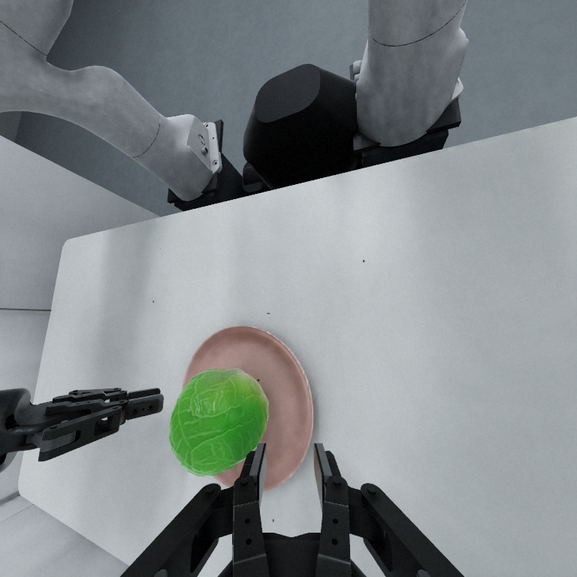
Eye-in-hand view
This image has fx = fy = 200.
Find the real distance, not the image one, between point x=354, y=267 and point x=492, y=364. Give it in inches. Answer in JSON. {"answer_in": 6.8}
Measured from the camera, is point x=492, y=364 farther than point x=533, y=84? Answer in JSON. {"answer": false}
Find the distance between point x=234, y=252 and the camera. Give it in inches. Answer in JSON. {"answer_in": 13.6}
Estimate the true distance between point x=271, y=454 and point x=533, y=84. Give it in inches. Answer in JSON. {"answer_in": 63.5}
what is distance of point x=354, y=267 to the camera
Give it in inches. Answer in JSON. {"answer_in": 10.7}
Pick the farther one: point x=364, y=183 or point x=104, y=361. Answer in JSON. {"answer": "point x=104, y=361"}
